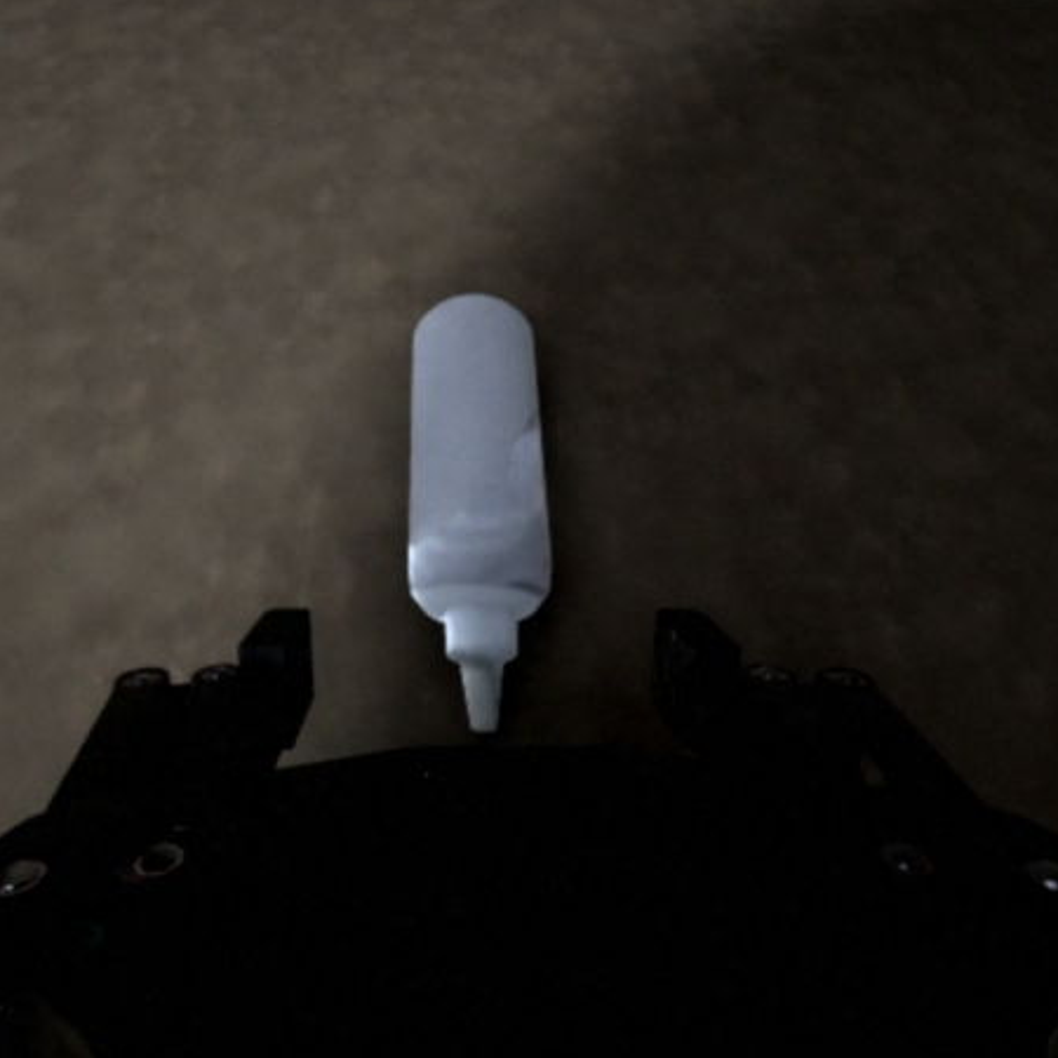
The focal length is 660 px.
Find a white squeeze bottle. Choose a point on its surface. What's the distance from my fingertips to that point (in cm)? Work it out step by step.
Where the fingertips would meet: pixel (484, 664), depth ~ 11.8 cm
White squeeze bottle: pixel (461, 447), depth ~ 17.8 cm
Ahead = object depth - fingertip depth = 17.8 - 11.8 = 6.0 cm
Right of the fingertips ~ -0.3 cm
Down from the fingertips ~ -4.6 cm
Distance = sqrt(ahead**2 + right**2 + down**2) = sqrt(6.0**2 + (-0.3)**2 + (-4.6)**2) = 7.6 cm
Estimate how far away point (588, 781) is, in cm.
6.2
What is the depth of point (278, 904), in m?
0.048
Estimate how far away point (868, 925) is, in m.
0.046
